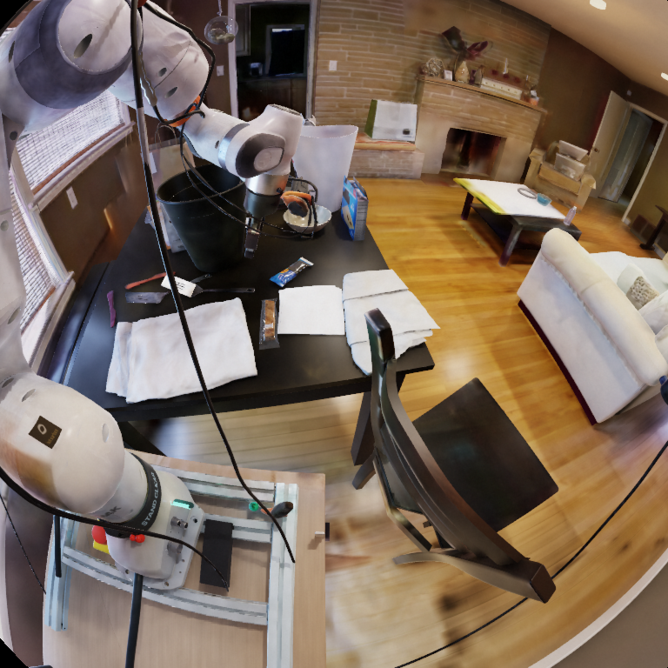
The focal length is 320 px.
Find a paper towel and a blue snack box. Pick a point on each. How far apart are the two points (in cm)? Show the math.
Paper towel: at (323, 318), depth ≈ 80.1 cm
Blue snack box: at (359, 202), depth ≈ 93.4 cm
Difference across the image ≈ 38.4 cm
Depth difference = 93.4 - 80.1 = 13.3 cm
Total distance = sqrt(difference across the image^2 + depth difference^2) = sqrt(38.4^2 + 13.3^2) = 40.6 cm
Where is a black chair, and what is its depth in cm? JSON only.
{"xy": [417, 469], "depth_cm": 37.4}
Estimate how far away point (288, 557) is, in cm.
42.4
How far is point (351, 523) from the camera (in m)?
1.126
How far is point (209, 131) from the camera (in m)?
0.437
